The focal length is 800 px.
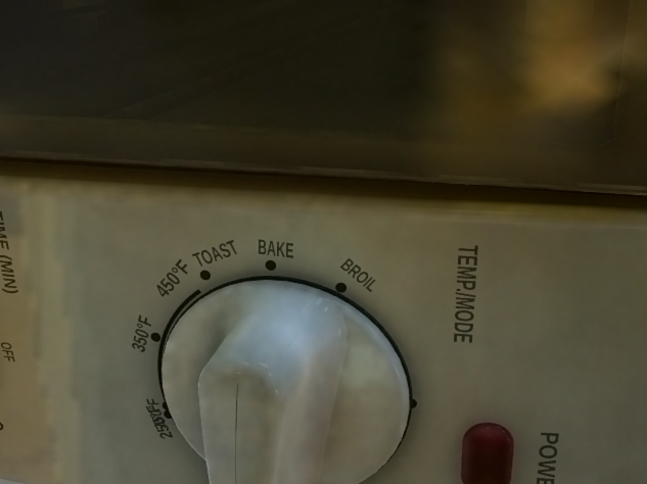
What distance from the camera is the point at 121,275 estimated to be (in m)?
0.128

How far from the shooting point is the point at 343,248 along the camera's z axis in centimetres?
11.7

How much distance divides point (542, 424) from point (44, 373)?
8.5cm

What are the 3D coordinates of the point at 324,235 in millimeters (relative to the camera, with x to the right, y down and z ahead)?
(0, -1, 117)

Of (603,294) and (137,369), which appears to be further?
(137,369)

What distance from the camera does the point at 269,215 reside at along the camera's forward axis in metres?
0.118

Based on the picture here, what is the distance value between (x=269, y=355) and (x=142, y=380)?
0.039 m

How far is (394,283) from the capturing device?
0.117 m

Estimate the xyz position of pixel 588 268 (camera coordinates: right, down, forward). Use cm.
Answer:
(3.7, 0.4, 11.0)

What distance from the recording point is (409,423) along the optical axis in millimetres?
126

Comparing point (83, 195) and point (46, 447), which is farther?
point (46, 447)

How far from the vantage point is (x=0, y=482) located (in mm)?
155

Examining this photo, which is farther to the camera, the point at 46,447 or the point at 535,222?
the point at 46,447

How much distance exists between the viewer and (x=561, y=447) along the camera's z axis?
122 millimetres

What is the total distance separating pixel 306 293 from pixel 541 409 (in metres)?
0.041

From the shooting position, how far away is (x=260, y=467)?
10.9cm

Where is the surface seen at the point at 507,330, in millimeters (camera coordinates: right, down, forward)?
(27, 13, 116)

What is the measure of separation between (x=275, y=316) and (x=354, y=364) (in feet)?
0.051

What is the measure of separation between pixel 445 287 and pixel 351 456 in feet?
0.108

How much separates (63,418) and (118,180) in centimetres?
4.7

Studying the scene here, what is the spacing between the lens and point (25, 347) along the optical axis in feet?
0.457
